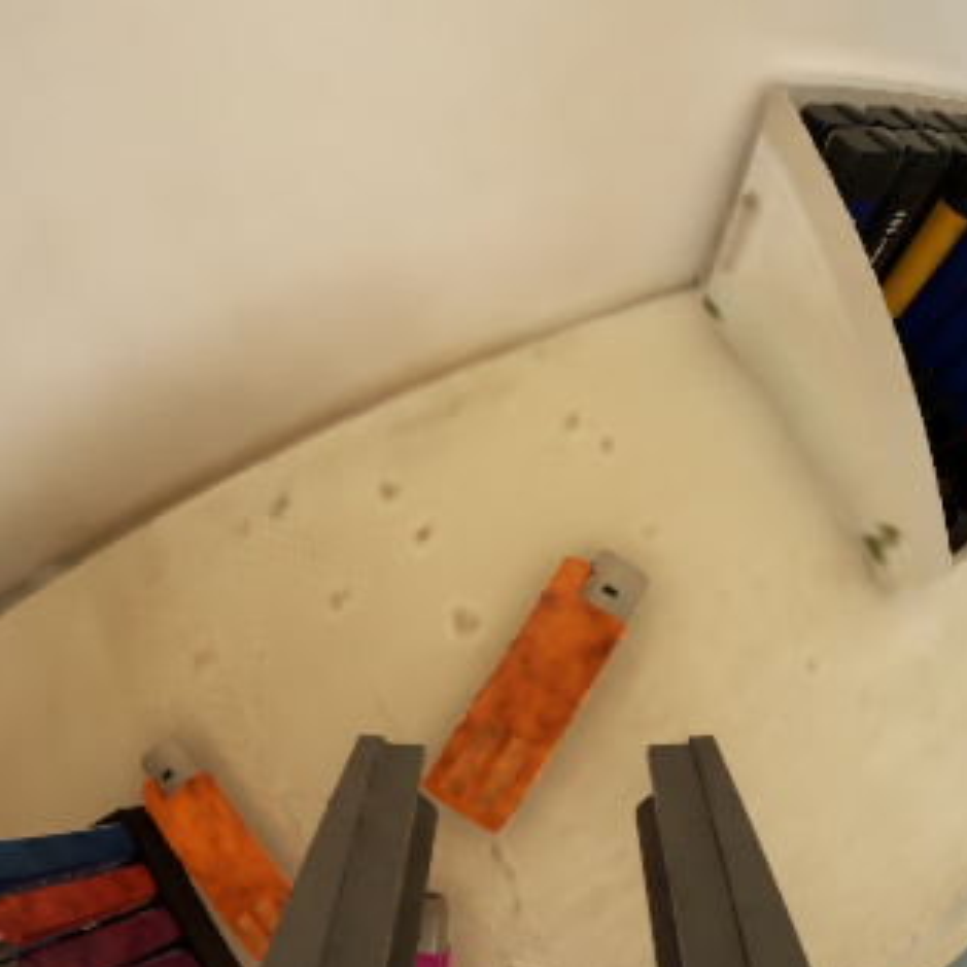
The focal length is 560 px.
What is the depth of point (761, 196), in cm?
12.9
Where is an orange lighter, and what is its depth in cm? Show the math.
Location: (563, 625)
Endpoints: (458, 812), (620, 556)
Apparent span = sqrt((620 - 458)^2 + (812 - 556)^2) = 303 px
Real span: about 7.6 cm
Depth = focal length * real span / apparent span = 560 * 7.6 / 303 = 14.0 cm
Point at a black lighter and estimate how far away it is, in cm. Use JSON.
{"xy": [912, 180], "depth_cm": 11.0}
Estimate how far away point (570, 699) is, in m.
0.133
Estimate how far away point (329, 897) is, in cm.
6.3
